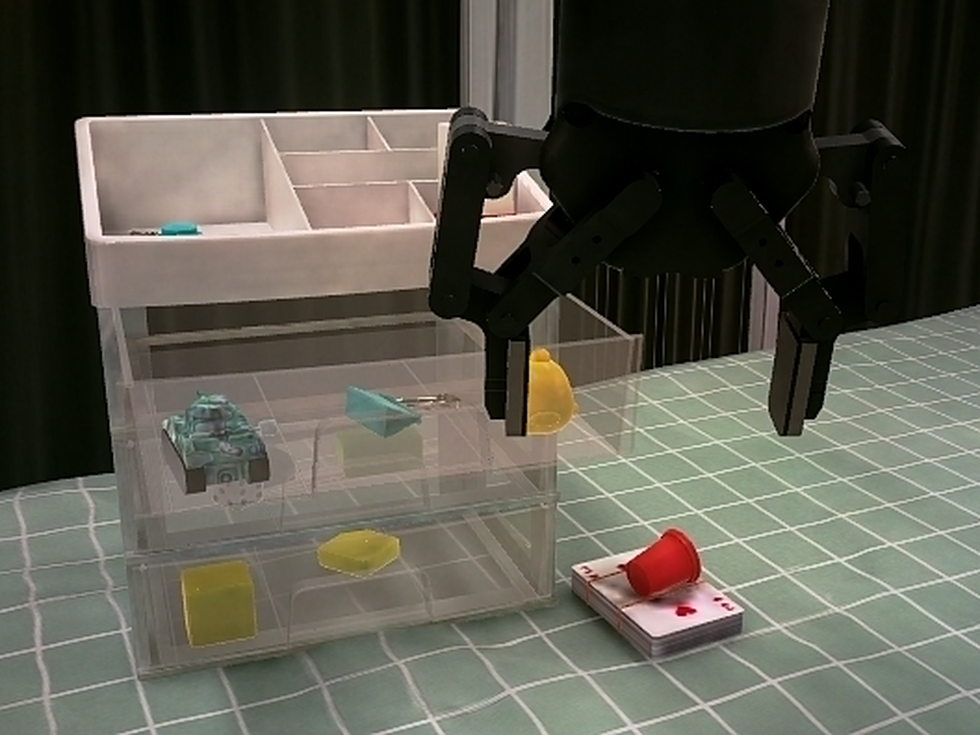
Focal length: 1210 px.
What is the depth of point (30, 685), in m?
0.56
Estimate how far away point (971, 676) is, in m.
0.58
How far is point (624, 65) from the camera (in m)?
0.32
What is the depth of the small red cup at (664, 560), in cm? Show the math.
Physical span ≈ 3.8 cm
Edge pixels: (625, 572), (696, 551)
Span in pixels = √((696 − 625)² + (572 − 551)²) = 74 px
Depth = focal length × physical span / span in pixels = 1210 × 3.8 / 74 = 62.1 cm
